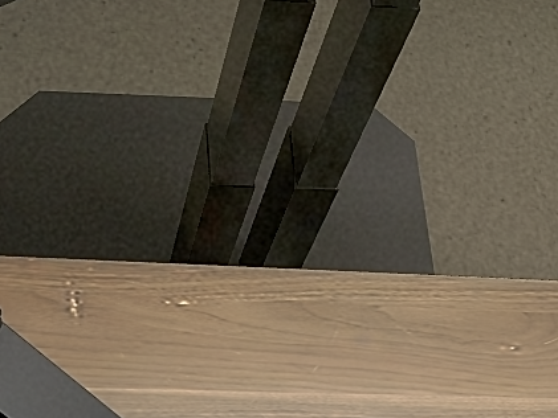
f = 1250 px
**Question:** Find how much deeper point (533, 70) is than point (477, 398) in this image. I need it in millimetres. Tell me briefly.
**Answer:** It's 1298 mm farther away.

**Question:** Find how much deeper point (463, 110) is than point (47, 326) in this image. I need it in millimetres. Tell me briefly.
**Answer:** It's 1264 mm farther away.

**Question:** What depth would a depth sensor at the camera report for point (310, 40) (millimetres)? Tell me briefly.
**Answer:** That's 2241 mm.

**Question:** How much distance separates the camera from point (423, 303) (millimetres)? Tell me briefly.
**Answer:** The depth is 1041 mm.

